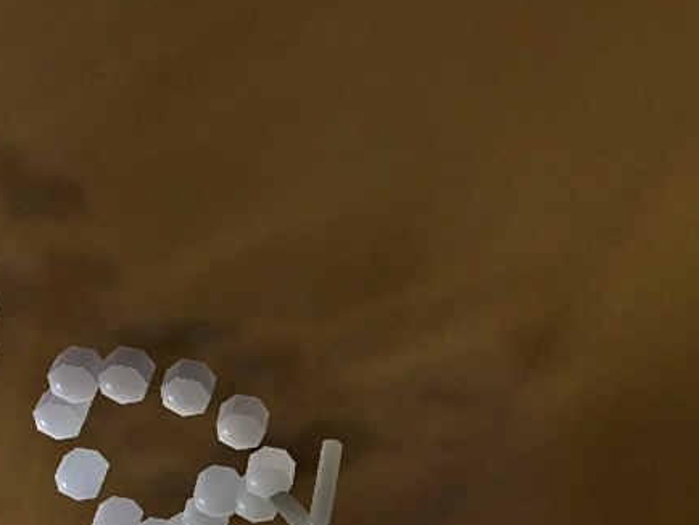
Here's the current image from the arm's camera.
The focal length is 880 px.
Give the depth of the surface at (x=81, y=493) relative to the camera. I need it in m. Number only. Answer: 0.072
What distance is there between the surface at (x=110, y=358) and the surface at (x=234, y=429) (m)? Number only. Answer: 0.011
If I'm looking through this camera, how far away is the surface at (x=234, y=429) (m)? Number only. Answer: 0.068
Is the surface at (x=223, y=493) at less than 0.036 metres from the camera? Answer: No
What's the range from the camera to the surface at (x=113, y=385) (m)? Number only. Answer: 0.066
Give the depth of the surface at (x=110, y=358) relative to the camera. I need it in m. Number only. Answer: 0.067
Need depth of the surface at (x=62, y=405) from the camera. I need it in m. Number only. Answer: 0.068
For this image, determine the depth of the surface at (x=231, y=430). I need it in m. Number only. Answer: 0.068
